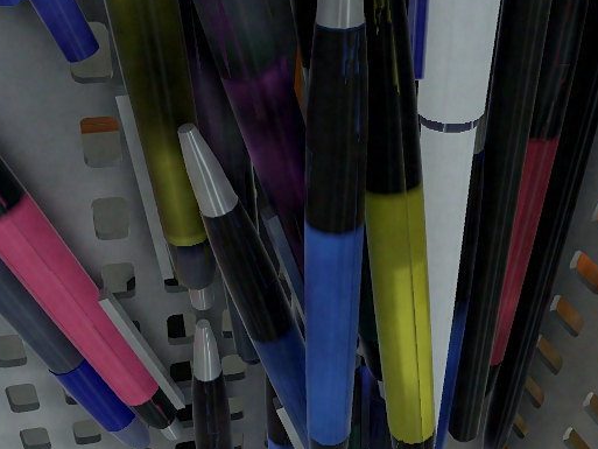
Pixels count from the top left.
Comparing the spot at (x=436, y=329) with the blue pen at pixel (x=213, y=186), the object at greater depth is the spot at (x=436, y=329).
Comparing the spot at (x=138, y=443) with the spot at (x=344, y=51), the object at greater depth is the spot at (x=138, y=443).
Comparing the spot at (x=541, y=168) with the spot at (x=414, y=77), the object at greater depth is the spot at (x=541, y=168).
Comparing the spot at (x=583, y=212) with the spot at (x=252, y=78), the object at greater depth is the spot at (x=583, y=212).
